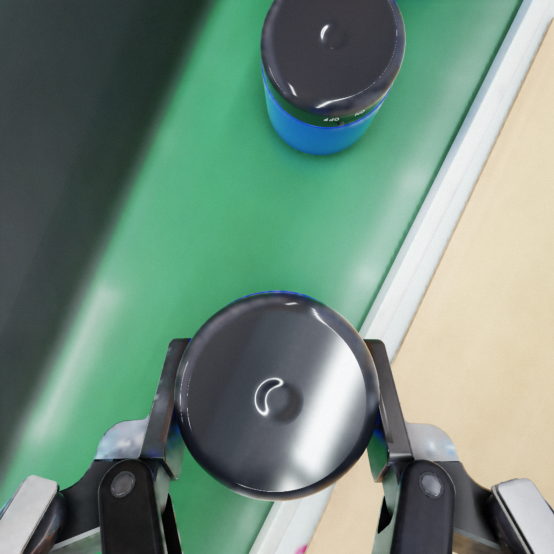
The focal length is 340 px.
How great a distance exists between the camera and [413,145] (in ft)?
0.615

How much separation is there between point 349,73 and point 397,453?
5.22 inches

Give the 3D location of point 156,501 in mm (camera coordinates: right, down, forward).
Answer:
(-28, 51, 79)

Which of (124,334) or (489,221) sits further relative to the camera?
(124,334)

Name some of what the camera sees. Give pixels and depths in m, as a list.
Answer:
- blue speaker (284, 416): 0.093 m

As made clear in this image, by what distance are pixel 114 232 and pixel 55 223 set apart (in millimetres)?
34

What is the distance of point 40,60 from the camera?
0.631 feet

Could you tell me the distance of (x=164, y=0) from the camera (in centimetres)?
18.9

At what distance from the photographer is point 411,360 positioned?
17.5 cm

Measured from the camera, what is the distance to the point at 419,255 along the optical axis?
0.578 ft

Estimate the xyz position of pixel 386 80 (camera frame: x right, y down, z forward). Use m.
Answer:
(0.043, -0.077, 0.135)

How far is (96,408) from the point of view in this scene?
7.87 inches

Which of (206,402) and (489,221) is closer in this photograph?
(206,402)

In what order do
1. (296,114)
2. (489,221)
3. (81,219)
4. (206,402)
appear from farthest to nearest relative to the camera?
(81,219), (489,221), (296,114), (206,402)

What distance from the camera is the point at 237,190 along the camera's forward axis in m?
0.192

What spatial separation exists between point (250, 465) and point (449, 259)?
137 millimetres

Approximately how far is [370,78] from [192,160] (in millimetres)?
102

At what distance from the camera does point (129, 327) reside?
197 mm
